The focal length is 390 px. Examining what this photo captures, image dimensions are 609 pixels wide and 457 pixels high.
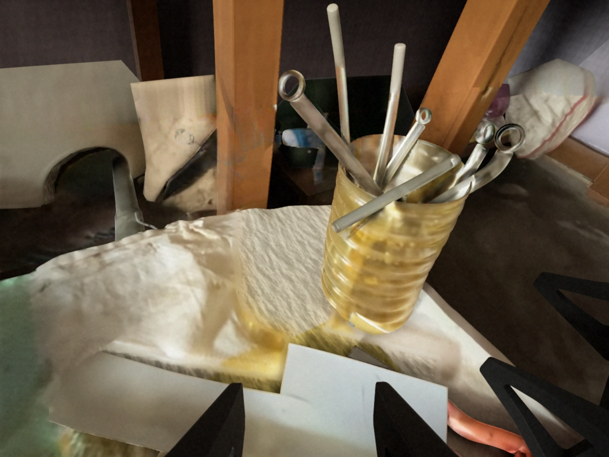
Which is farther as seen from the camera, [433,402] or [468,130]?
[468,130]

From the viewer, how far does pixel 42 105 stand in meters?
0.459

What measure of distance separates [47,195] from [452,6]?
115.4 cm

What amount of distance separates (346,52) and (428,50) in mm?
309

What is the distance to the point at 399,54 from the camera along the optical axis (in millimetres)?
263

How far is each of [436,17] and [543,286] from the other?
107.2cm

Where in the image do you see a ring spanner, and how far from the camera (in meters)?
(480,178), 0.262 meters

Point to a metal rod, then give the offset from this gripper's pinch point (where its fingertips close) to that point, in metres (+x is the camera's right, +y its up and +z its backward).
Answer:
(340, 150), offset (0.023, 0.096, -0.153)

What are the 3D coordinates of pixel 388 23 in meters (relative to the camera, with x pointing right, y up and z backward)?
(0.228, 0.556, -1.056)

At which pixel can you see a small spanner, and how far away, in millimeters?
(408, 144), 299 millimeters

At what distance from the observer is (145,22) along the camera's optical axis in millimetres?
718

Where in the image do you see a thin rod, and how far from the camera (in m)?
(331, 11), 0.191 m

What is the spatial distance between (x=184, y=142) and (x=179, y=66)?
1.584 ft

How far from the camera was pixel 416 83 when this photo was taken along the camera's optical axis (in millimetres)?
1258

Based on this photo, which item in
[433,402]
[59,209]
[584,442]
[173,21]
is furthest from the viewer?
[173,21]

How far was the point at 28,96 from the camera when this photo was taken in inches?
17.77

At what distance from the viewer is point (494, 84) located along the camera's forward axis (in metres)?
0.417

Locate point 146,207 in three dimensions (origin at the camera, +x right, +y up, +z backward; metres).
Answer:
(-0.246, 0.033, -0.607)

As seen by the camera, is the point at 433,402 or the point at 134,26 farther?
the point at 134,26

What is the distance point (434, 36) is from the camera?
46.00 inches

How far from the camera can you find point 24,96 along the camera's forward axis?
0.450m
